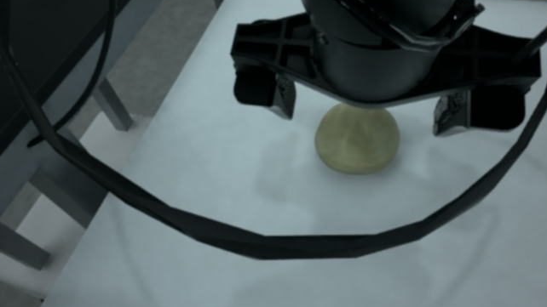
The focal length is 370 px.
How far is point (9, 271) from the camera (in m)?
0.844
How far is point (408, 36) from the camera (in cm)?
11.4
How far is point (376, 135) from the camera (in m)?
0.253
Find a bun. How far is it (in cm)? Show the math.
Pixel: (346, 150)
Edge pixels: (315, 135), (399, 145)
Size in the image = sqrt((399 - 315)^2 + (145 - 135)^2) = 85 px
Physical size: about 6.0 cm
Depth = focal length * physical size / size in the image = 370 * 6.0 / 85 = 26.1 cm
